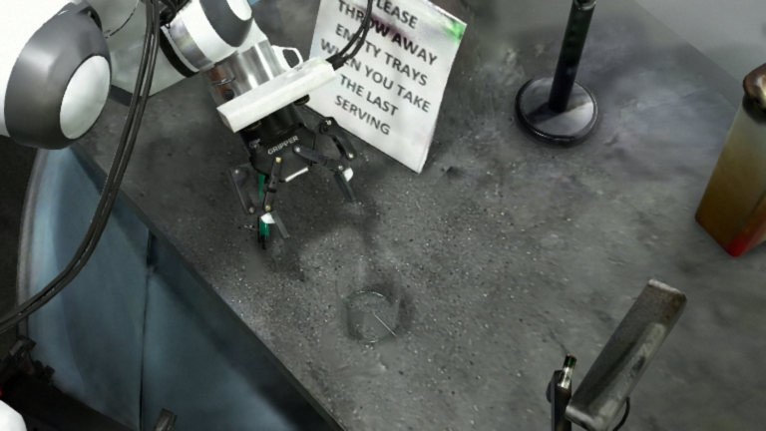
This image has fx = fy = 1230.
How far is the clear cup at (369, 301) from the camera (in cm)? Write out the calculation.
Actual size ≈ 11.4 cm
Edges: (369, 254), (369, 344)
Size in pixels = 344 − 254 = 90 px
Depth = focal length × actual size ÷ size in pixels = 1230 × 11.4 ÷ 90 = 155.8 cm
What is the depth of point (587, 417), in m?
1.09
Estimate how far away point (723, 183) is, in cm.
154.5
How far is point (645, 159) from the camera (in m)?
1.70
